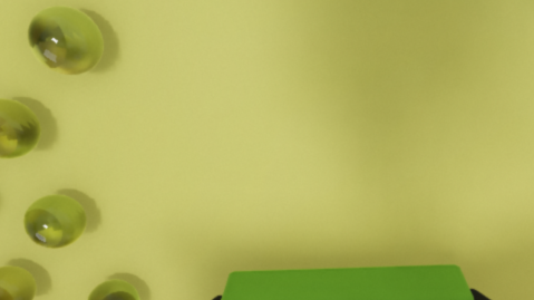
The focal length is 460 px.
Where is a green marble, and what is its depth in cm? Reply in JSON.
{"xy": [69, 46], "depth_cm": 8.5}
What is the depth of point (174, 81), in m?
0.101
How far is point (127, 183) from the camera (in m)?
0.113
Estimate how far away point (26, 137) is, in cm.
9.7
